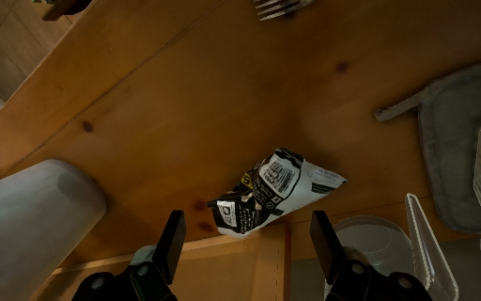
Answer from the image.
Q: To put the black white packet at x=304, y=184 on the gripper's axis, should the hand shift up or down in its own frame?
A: down
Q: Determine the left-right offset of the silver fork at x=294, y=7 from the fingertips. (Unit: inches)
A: 1.8 inches to the right
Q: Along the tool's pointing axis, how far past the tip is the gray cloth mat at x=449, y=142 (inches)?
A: 3.1 inches
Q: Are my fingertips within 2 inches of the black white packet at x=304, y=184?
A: no
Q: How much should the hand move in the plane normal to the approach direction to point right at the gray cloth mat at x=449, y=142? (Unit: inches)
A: 8.3 inches to the right, then 0.6 inches up
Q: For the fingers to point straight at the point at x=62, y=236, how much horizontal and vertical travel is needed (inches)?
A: 11.6 inches to the left, then 6.9 inches down
